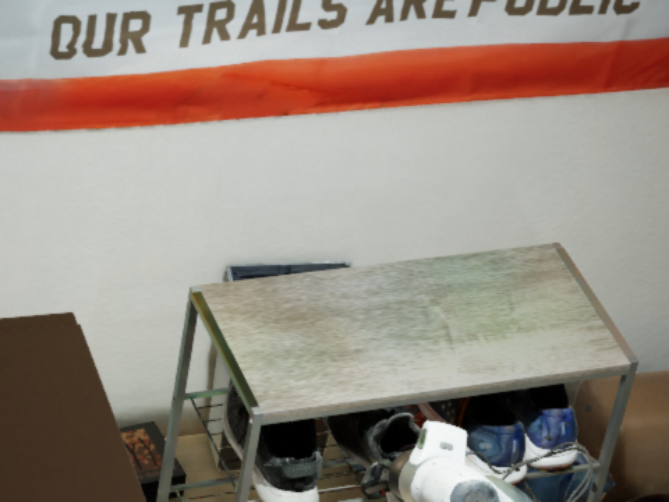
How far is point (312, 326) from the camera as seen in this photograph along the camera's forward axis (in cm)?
445.9

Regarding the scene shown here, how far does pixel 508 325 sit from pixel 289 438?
0.38 m

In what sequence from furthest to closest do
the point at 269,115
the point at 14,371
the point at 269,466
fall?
the point at 269,115
the point at 269,466
the point at 14,371

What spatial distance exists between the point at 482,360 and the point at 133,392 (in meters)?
0.88

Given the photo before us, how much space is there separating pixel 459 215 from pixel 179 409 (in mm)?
724

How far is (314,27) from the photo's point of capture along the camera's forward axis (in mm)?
4703

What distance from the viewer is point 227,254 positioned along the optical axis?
4988mm

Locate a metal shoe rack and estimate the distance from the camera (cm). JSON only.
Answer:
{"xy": [542, 311], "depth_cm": 457.3}

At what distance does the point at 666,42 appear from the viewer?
4.96 metres

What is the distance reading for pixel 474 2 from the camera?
4786mm

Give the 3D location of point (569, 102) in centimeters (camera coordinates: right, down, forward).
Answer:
(39.6, -25.1, 500.8)

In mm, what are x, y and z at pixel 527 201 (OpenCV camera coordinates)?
(333, -85, 5122)

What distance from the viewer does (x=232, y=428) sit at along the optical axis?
4531 mm

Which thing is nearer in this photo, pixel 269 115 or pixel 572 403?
pixel 269 115

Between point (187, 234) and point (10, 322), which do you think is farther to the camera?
point (187, 234)

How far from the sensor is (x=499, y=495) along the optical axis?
4085mm

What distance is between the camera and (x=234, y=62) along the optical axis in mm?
4696

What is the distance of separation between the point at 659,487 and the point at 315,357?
3.932 feet
